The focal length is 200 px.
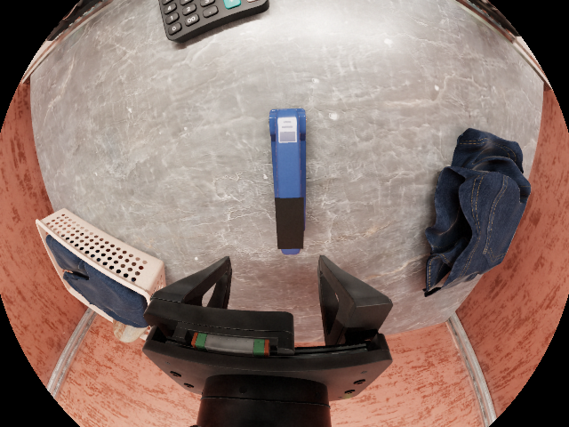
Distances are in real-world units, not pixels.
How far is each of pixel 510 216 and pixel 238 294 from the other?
1.567ft

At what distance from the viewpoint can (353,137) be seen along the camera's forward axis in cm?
20.7

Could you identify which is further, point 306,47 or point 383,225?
point 383,225

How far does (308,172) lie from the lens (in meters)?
0.230

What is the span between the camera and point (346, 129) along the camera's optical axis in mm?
203

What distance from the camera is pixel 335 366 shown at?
0.055 meters

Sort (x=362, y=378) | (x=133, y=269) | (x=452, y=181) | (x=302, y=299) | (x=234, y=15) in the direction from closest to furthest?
(x=362, y=378) → (x=234, y=15) → (x=452, y=181) → (x=133, y=269) → (x=302, y=299)

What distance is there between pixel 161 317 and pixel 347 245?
0.255 m

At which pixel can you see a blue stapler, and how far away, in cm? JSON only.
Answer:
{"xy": [292, 238], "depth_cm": 20.8}

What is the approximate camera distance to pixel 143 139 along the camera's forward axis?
0.211 meters

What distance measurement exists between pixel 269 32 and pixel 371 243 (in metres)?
0.299

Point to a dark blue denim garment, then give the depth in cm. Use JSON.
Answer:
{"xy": [495, 209], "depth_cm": 16.4}

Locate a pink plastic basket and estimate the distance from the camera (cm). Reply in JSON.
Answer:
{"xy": [152, 269], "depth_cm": 28.5}

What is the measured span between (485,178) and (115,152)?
1.595ft

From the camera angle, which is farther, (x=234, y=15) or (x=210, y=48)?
(x=210, y=48)

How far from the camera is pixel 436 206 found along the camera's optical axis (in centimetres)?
21.8

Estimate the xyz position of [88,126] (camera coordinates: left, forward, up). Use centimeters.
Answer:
(30.9, 19.3, 13.7)

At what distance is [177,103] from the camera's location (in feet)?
0.625

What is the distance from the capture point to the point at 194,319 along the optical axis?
0.071m

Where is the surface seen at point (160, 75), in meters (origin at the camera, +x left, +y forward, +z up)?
(0.147, 0.171, 0.164)
